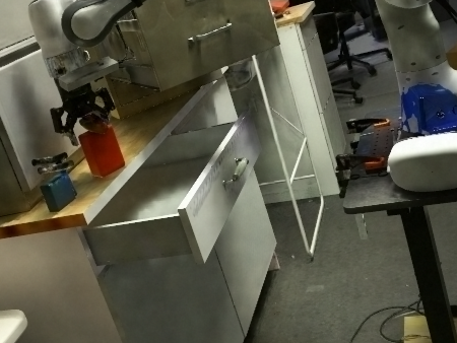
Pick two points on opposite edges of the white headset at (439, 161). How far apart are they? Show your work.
Real span ≈ 11.1 cm
Edge pixels: (435, 134), (443, 189)
Span in the image = √((443 - 435)² + (189 - 134)²) = 56 px
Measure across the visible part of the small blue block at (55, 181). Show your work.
Real span ≈ 7.2 cm
Edge pixels: (39, 187), (70, 177)
Span in the image = √((70 - 39)² + (187 - 177)²) = 33 px
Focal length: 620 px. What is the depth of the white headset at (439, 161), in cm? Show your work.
Depth = focal length × real span / span in the image = 620 × 11.1 / 56 = 122.9 cm
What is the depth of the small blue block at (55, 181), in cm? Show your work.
Depth = focal length × real span / span in the image = 620 × 7.2 / 33 = 135.3 cm
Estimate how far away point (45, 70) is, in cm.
153.3
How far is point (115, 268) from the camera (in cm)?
138.7
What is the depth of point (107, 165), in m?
1.450
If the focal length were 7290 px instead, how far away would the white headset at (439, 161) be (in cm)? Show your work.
Depth = focal length × real span / span in the image = 7290 × 11.1 / 56 = 1445.0 cm
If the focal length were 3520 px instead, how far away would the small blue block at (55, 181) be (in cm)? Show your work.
Depth = focal length × real span / span in the image = 3520 × 7.2 / 33 = 768.0 cm
